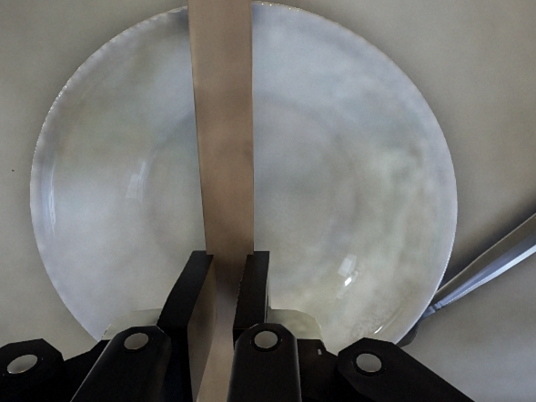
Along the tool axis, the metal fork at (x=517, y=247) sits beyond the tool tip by 3.4 cm.
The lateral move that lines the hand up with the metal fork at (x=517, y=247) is 10.8 cm to the right.
